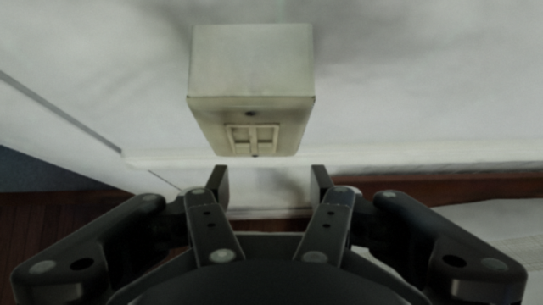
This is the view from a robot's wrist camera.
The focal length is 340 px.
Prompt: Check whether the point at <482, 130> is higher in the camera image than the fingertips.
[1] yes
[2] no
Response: [1] yes

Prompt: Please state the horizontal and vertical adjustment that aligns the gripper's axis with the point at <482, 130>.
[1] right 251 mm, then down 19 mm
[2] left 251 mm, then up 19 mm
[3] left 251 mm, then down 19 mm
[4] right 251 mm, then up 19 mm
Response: [1] right 251 mm, then down 19 mm

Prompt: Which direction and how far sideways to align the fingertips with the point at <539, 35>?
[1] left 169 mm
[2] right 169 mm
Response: [2] right 169 mm

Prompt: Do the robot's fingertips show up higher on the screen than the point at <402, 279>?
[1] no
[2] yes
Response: [2] yes

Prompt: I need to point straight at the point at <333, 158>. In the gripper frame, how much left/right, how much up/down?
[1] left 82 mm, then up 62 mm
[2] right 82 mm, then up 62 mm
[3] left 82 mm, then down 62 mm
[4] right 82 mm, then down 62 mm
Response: [4] right 82 mm, then down 62 mm

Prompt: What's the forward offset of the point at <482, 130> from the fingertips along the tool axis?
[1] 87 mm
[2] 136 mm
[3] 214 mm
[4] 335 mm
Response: [3] 214 mm

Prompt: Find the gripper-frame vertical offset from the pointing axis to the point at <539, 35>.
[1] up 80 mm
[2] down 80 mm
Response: [1] up 80 mm

